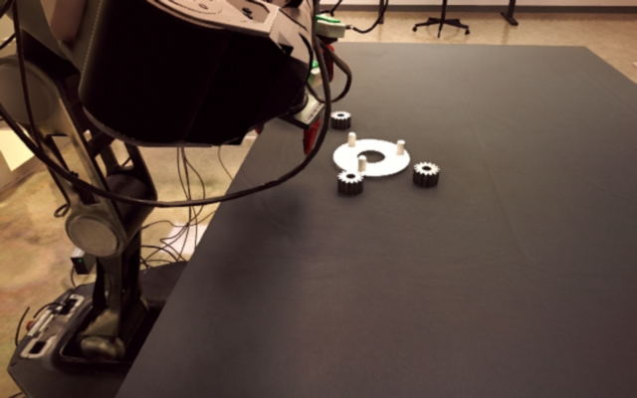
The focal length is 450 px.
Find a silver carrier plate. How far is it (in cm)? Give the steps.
Location: (355, 148)
Endpoints: (334, 151), (408, 163)
Size in the image = sqrt((408 - 334)^2 + (163 - 151)^2) = 75 px
Real size: about 13.9 cm
Distance = focal length * real size / size in the image = 450 * 13.9 / 75 = 83.4 cm
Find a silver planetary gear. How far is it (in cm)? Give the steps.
Location: (431, 175)
Endpoints: (413, 173), (438, 177)
Size in the image = sqrt((438 - 413)^2 + (177 - 173)^2) = 25 px
Real size: about 4.2 cm
Distance = focal length * real size / size in the image = 450 * 4.2 / 25 = 75.6 cm
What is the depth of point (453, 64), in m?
1.287
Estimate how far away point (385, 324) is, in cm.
50.3
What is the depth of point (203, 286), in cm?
55.9
